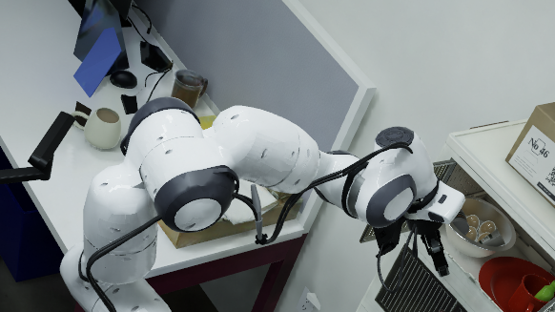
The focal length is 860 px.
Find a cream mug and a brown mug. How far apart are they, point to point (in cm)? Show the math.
Cream mug: at (101, 132), depth ≈ 260.5 cm
Brown mug: at (184, 90), depth ≈ 289.8 cm
Offset across the image ≈ 26.7 cm
Depth offset = 289.8 - 260.5 = 29.3 cm
Distance = √(offset across the image² + depth offset²) = √(26.7² + 29.3²) = 39.6 cm
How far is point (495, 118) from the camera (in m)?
2.186
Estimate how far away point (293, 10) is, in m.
2.572
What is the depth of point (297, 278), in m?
2.964
